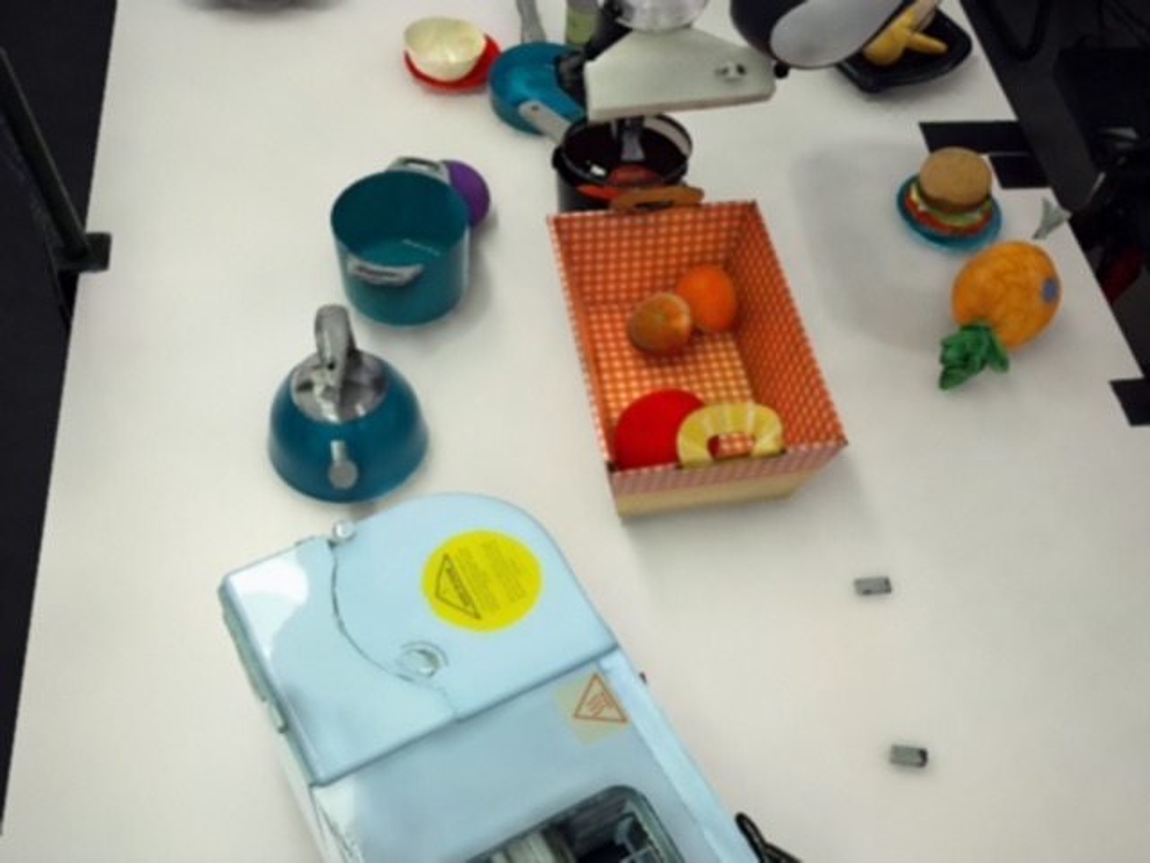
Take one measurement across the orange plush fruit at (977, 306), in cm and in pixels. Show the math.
Actual size ≈ 7.7 cm
Edges: (952, 285), (1022, 345)
Size in the image = √((1022 - 952)² + (345 - 285)²) = 92 px
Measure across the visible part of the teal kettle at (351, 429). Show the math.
Actual size ≈ 12.4 cm
Edges: (266, 440), (427, 421)
Size in the image = √((427 - 266)² + (440 - 421)²) = 162 px
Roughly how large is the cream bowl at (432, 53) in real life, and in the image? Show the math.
Actual size ≈ 7.8 cm
Edges: (406, 48), (484, 48)
Size in the image = 484 - 406 = 78 px
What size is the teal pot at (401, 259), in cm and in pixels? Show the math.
Actual size ≈ 14.8 cm
Edges: (399, 156), (399, 326)
Size in the image = 326 - 156 = 170 px
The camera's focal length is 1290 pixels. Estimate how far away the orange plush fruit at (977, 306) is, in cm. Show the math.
Distance = focal length × actual size / size in the image = 1290 × 7.7 / 92 = 108.0 cm
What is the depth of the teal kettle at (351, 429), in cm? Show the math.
Distance = focal length × actual size / size in the image = 1290 × 12.4 / 162 = 98.7 cm
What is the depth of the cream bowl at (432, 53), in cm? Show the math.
Distance = focal length × actual size / size in the image = 1290 × 7.8 / 78 = 129.0 cm
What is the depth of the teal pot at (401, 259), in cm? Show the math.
Distance = focal length × actual size / size in the image = 1290 × 14.8 / 170 = 112.3 cm
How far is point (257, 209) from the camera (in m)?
1.176
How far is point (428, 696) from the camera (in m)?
0.675
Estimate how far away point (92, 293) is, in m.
1.103
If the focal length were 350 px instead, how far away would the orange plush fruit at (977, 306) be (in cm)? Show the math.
Distance = focal length × actual size / size in the image = 350 × 7.7 / 92 = 29.3 cm
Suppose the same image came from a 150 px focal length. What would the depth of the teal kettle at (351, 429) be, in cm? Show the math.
Distance = focal length × actual size / size in the image = 150 × 12.4 / 162 = 11.5 cm
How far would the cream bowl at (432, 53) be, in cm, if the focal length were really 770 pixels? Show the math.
Distance = focal length × actual size / size in the image = 770 × 7.8 / 78 = 77.0 cm
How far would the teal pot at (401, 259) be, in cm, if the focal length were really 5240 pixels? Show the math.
Distance = focal length × actual size / size in the image = 5240 × 14.8 / 170 = 456.2 cm
